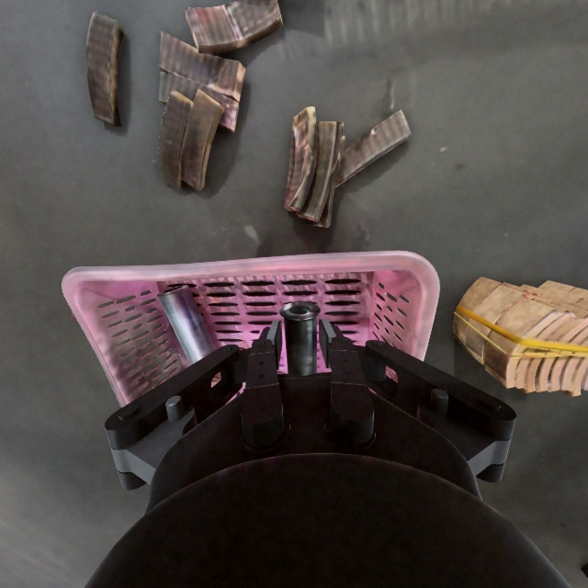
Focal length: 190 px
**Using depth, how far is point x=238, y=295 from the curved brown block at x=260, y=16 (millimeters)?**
214 mm.

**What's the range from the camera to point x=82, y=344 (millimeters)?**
270 mm.

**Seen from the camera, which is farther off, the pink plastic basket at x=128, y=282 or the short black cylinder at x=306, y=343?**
The pink plastic basket.

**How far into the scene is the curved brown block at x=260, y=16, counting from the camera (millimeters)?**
133 mm.

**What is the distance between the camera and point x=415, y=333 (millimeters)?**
133 mm.

